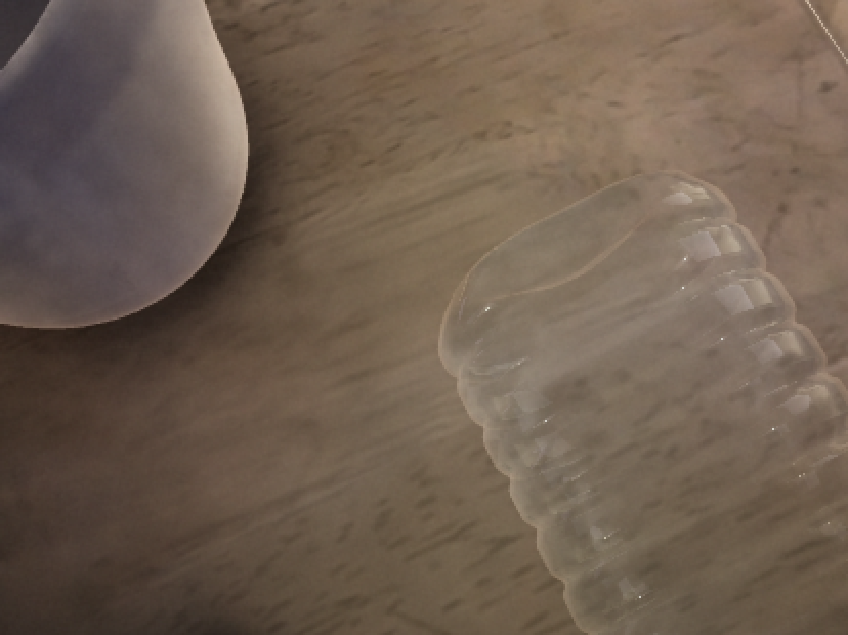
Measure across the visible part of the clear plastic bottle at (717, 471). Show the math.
True size ≈ 6.0 cm
Edge pixels: (551, 575), (847, 391)
Size in pixels = sqrt((847 - 551)^2 + (575 - 391)^2) = 349 px
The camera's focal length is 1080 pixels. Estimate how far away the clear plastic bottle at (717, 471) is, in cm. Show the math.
Depth = focal length * true size / size in pixels = 1080 * 6.0 / 349 = 18.6 cm
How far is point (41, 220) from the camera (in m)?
0.165
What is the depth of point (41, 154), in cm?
15.3
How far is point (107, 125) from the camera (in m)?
0.161
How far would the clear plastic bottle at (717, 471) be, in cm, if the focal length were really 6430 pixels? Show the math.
Depth = focal length * true size / size in pixels = 6430 * 6.0 / 349 = 110.5 cm
